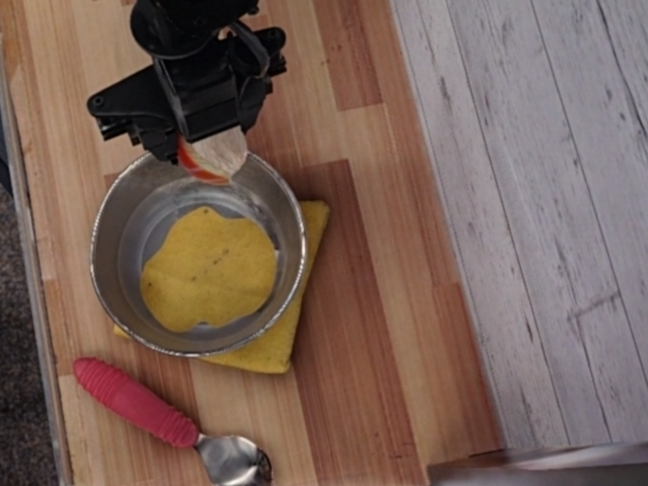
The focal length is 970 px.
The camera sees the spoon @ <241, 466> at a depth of 55.1 centimeters.
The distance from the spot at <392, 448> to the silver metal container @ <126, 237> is 19.6 centimeters.
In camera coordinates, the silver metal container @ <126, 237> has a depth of 56.0 centimeters.
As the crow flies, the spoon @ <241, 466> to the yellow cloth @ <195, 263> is 11.9 centimeters.
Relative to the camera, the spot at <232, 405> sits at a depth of 56.0 centimeters.
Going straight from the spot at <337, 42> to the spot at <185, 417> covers 25.0 centimeters.
